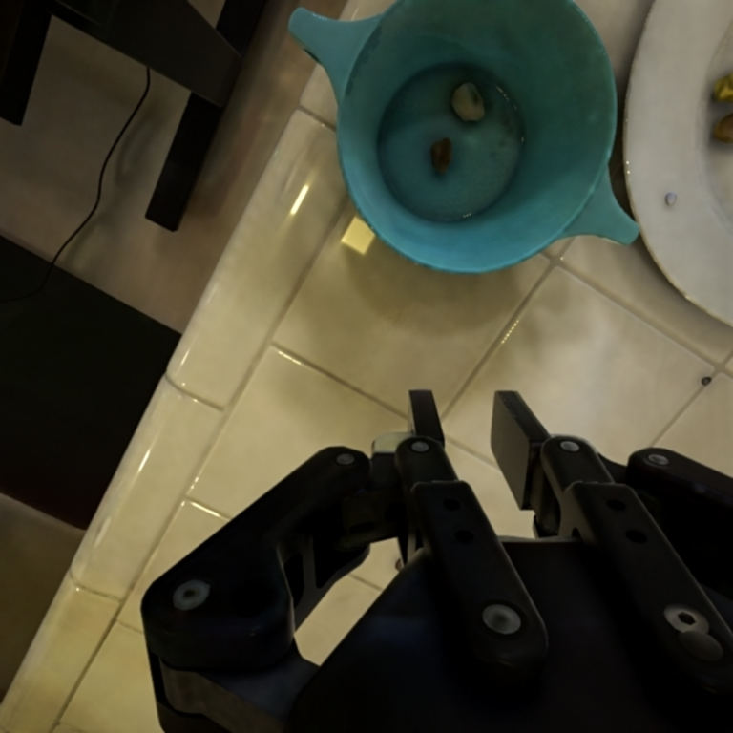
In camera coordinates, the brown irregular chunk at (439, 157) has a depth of 22.6 centimeters.
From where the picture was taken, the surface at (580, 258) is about 25.4 centimeters away.
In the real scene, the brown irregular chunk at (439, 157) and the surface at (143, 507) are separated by 25.4 centimeters, point to point.
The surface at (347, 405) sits 28.1 centimeters from the camera.
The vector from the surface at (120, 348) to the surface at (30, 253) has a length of 28.7 centimeters.
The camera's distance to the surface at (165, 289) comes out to 119.6 centimeters.
